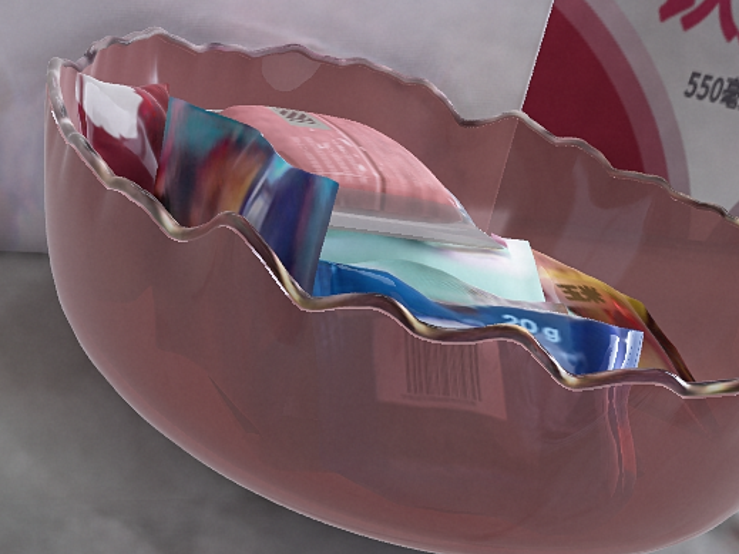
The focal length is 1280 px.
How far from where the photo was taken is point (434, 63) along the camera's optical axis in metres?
0.459

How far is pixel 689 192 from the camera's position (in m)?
0.616

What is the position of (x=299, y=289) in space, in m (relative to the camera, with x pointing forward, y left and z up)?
(0.254, 0.014, -0.003)

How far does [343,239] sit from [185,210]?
47 mm

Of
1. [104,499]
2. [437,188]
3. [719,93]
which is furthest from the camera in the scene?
[719,93]

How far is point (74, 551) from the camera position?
276 millimetres

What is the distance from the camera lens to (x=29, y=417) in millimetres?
324

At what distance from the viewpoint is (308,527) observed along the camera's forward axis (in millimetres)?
312

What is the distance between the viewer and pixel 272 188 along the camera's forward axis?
27.6 centimetres

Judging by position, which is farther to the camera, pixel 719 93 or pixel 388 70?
pixel 719 93

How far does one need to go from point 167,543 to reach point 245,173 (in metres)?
0.086

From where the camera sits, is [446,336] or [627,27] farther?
[627,27]

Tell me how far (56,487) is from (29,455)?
0.015m

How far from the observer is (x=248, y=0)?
41.3 cm

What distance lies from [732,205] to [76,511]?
1.412ft

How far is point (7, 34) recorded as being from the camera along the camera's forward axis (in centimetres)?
37.8

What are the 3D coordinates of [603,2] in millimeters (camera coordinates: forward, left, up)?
(549, -100, 118)

